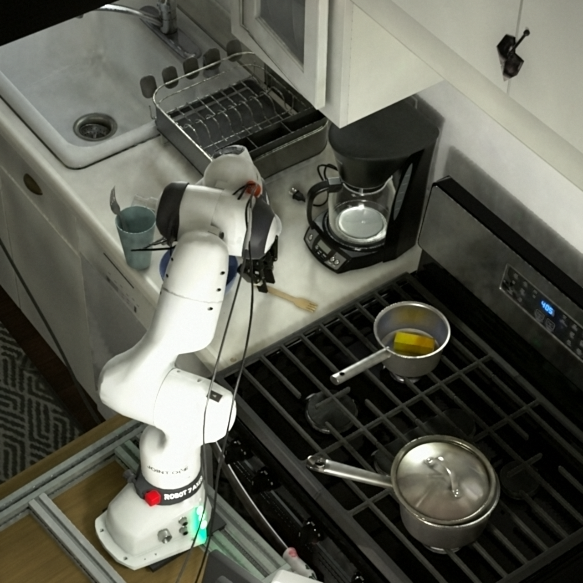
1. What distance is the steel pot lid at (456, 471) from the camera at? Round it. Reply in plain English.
The depth is 3.0 m.
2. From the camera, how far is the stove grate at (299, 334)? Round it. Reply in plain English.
3.3 m.
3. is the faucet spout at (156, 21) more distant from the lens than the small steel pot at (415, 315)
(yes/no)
Yes.
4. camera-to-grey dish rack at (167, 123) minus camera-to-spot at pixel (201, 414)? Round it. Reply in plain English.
By about 1.0 m.
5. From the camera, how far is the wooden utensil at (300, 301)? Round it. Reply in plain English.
Its depth is about 3.5 m.
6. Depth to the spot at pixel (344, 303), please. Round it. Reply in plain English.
It's 3.5 m away.
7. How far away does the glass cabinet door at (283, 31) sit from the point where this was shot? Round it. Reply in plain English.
Approximately 3.1 m.
